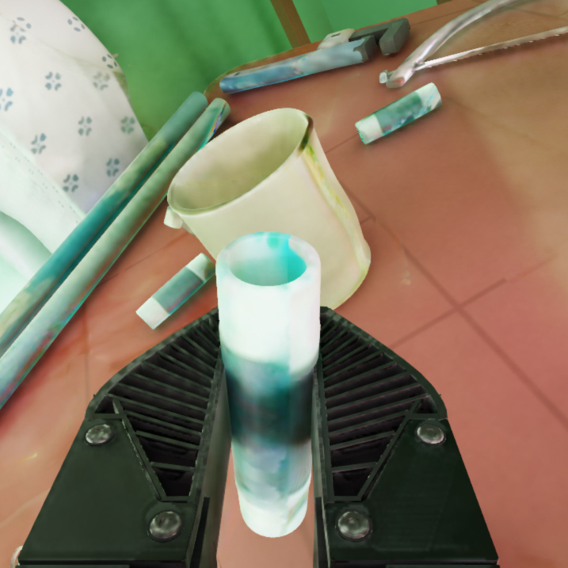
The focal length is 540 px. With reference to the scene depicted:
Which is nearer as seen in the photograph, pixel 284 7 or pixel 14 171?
pixel 14 171

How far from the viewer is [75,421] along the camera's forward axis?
1.278 feet

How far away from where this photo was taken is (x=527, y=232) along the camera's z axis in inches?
12.42

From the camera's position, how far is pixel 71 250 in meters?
0.55

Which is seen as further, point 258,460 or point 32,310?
point 32,310

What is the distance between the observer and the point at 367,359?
0.380 feet

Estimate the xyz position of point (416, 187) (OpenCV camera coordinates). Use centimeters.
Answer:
(9.7, -7.1, 39.7)

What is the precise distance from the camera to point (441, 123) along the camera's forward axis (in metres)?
0.44

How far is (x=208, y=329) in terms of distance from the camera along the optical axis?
0.415 feet

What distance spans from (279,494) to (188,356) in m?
0.05

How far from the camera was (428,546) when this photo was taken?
7.6 centimetres

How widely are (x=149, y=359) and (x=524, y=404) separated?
192mm

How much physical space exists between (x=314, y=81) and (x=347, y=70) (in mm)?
43

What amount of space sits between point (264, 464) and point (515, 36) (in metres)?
0.49

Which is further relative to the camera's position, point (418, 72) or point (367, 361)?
point (418, 72)

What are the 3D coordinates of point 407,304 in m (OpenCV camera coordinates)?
(0.073, 0.012, 0.320)

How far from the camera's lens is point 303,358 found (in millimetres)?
108
